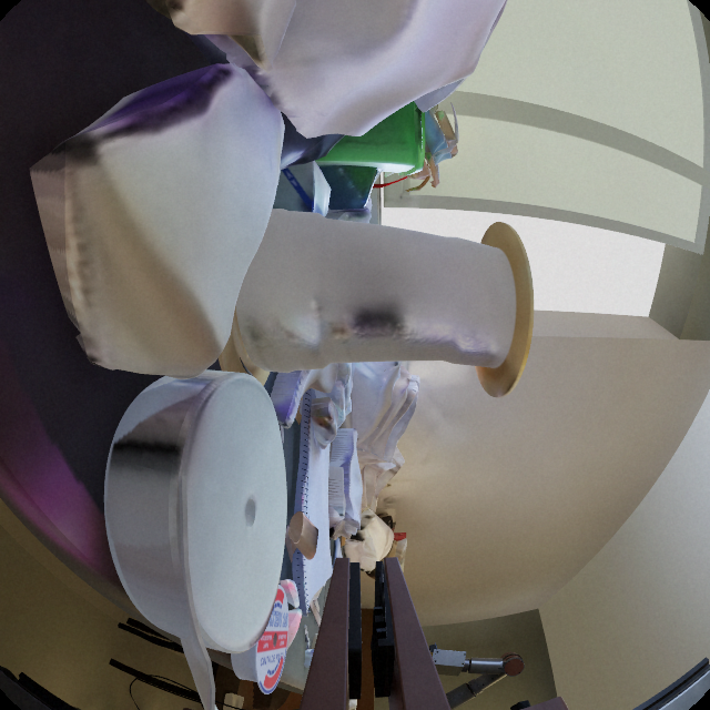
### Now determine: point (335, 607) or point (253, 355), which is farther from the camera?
point (253, 355)

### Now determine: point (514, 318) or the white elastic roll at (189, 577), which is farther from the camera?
point (514, 318)

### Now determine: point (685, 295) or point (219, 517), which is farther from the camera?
point (685, 295)

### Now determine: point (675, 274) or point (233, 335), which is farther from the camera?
point (675, 274)

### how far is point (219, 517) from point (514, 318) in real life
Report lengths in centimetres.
16.9 cm

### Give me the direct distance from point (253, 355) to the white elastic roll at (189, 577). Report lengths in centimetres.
13.6 cm

